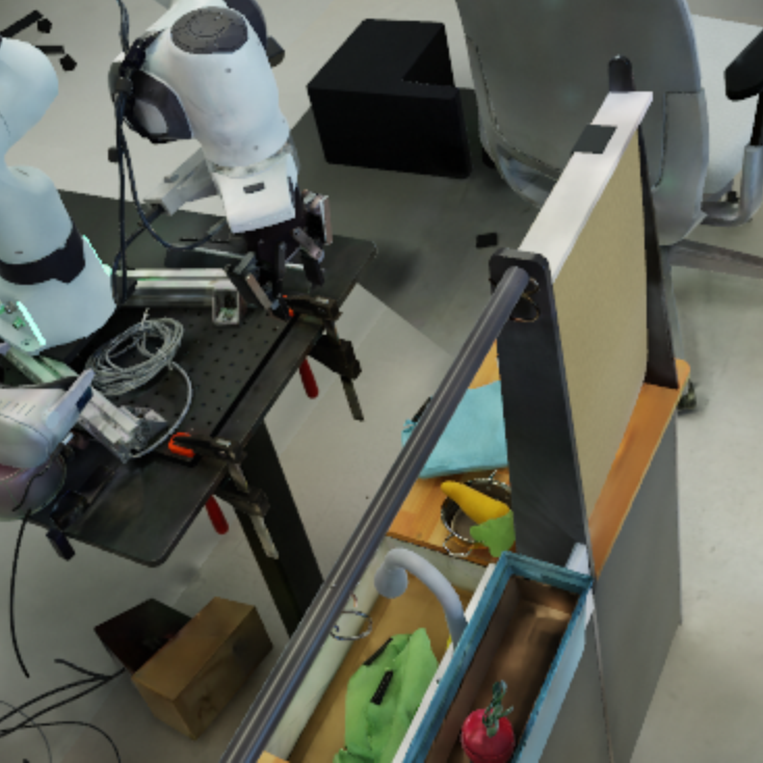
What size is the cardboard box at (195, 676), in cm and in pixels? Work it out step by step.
Physical span ≈ 25.5 cm
Endpoints: (155, 717), (258, 613)
Span in the image = √((258 - 155)² + (717 - 613)²) = 146 px
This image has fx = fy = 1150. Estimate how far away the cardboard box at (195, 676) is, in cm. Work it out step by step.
Distance from the camera = focal length × physical span / span in the image = 1150 × 25.5 / 146 = 200.9 cm
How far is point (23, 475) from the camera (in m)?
1.426
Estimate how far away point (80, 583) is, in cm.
228.8
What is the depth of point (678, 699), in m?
1.812
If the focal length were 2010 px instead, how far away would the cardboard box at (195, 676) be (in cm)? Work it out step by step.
Distance from the camera = focal length × physical span / span in the image = 2010 × 25.5 / 146 = 351.1 cm
